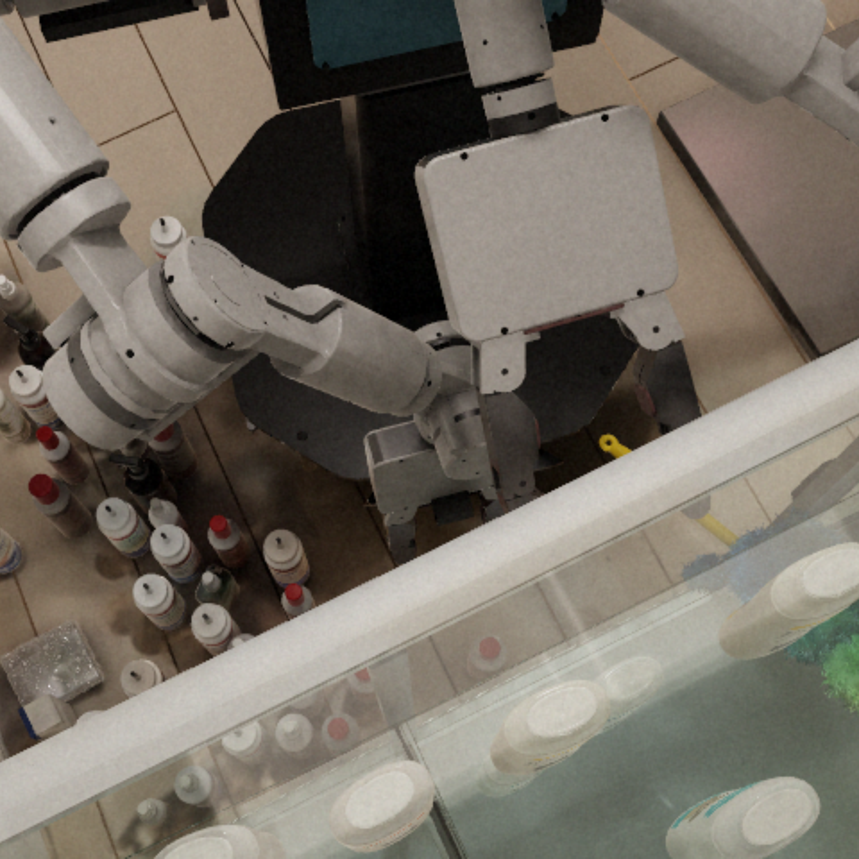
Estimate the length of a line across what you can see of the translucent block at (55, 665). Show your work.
Real size ~ 11.4 cm
Opposite edges: (12, 687), (91, 648)
Size in the image = sqrt((91 - 12)**2 + (687 - 648)**2) = 88 px
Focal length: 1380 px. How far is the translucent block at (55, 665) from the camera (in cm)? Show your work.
Distance from the camera = focal length * real size / size in the image = 1380 * 11.4 / 88 = 178.8 cm
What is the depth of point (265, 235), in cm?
176.9
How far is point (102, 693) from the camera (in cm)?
185.6
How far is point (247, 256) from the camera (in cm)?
176.1
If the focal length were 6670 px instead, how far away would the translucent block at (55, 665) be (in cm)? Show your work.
Distance from the camera = focal length * real size / size in the image = 6670 * 11.4 / 88 = 864.1 cm
